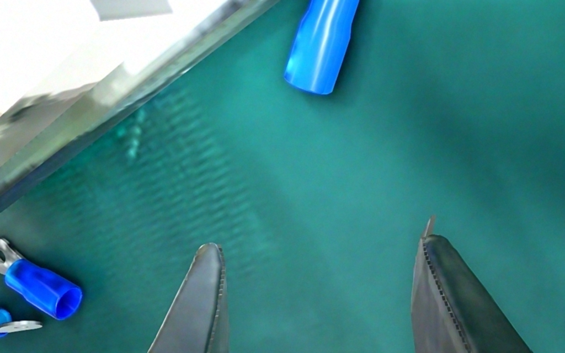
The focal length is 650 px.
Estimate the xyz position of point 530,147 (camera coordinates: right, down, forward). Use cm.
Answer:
(5.6, -0.7, 14.6)

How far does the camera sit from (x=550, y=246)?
0.150m

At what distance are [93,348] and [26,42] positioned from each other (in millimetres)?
123

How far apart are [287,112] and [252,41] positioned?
20 millimetres

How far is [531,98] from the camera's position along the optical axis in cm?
14.3

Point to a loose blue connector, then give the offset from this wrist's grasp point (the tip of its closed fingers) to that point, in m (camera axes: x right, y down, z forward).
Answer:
(307,62), offset (-0.001, -0.041, 0.037)

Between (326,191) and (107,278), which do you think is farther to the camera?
(107,278)

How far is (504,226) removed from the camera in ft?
0.504

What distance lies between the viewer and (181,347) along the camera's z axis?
0.274 ft

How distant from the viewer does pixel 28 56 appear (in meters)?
0.142

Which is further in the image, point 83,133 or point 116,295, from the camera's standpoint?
point 116,295

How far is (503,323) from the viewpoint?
8.6 cm

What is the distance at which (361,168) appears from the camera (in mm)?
165

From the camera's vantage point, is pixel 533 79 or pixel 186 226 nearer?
pixel 533 79

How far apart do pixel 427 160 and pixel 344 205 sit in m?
0.026

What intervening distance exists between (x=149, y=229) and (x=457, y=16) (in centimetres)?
11.1

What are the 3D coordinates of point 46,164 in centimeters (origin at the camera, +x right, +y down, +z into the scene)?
(-7.0, -0.4, 19.3)

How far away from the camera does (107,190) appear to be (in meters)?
0.203
